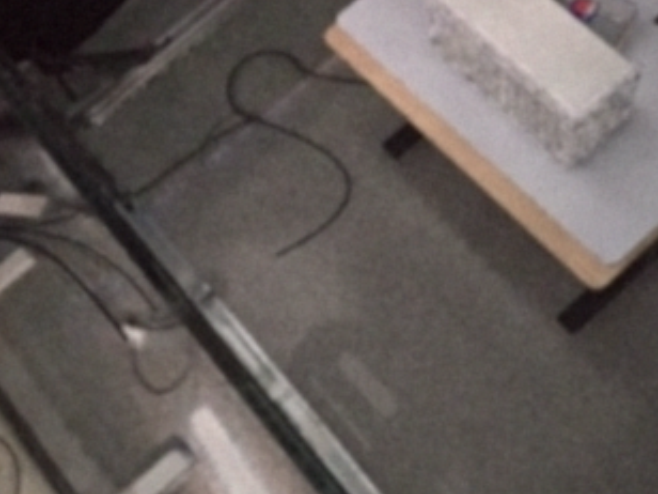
<question>What is the Euclidean distance between the white wire basket at (492, 7) and the spot at pixel (547, 227)?</question>
<answer>~1.4 feet</answer>
<question>I'd like the distance from the camera to the white wire basket at (492, 7).</question>
<answer>About 5.7 feet from the camera.</answer>
<question>Estimate how far from the lens the spot at pixel (13, 41) is.</question>
<answer>It's 9.1 feet away.</answer>
<question>Depth-wise, which is further back, the spot at pixel (41, 473) or the spot at pixel (592, 135)?</question>
<answer>The spot at pixel (41, 473), I'd say.</answer>
<question>Range to the spot at pixel (584, 88)?</question>
<answer>It's roughly 5.4 feet from the lens.</answer>
<question>distance from camera to the spot at pixel (547, 227)?</question>
<answer>Roughly 5.9 feet from the viewpoint.</answer>
<question>So how far away from us is the spot at pixel (334, 482) in this picture?</question>
<answer>The spot at pixel (334, 482) sits about 5.0 feet away.</answer>
<question>What depth does the camera see the spot at pixel (82, 458) at?</question>
<answer>Looks like 8.1 feet.</answer>
